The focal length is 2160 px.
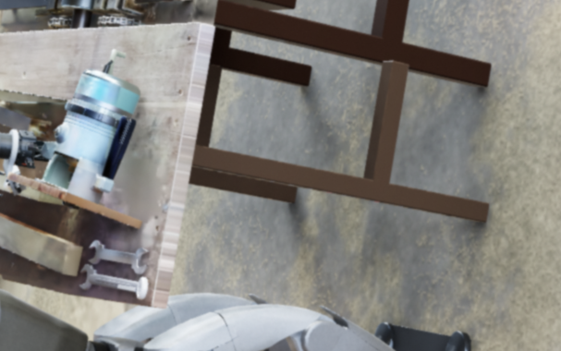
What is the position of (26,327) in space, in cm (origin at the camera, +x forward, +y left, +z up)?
(400.6, 47.1, -28.2)

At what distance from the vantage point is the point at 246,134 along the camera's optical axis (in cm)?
537.9

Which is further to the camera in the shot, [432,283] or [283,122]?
[283,122]

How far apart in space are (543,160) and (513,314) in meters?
0.311

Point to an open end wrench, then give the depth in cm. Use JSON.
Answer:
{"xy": [133, 257], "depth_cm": 384.4}

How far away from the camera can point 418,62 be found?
4.396 m

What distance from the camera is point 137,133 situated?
393.5 cm

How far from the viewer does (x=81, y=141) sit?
386.8cm

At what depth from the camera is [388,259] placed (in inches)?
185.69

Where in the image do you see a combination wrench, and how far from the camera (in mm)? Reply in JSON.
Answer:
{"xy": [143, 284], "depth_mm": 3776}

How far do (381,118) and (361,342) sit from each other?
17.45 inches

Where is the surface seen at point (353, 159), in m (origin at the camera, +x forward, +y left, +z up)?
(4.912, -0.166, 0.037)

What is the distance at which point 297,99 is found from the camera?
518.3cm

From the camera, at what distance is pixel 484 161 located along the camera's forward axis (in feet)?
14.621

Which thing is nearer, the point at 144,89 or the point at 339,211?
the point at 144,89

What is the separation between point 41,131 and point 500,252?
0.951m

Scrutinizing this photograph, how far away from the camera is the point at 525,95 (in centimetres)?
436.8

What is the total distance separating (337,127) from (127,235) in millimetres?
1190
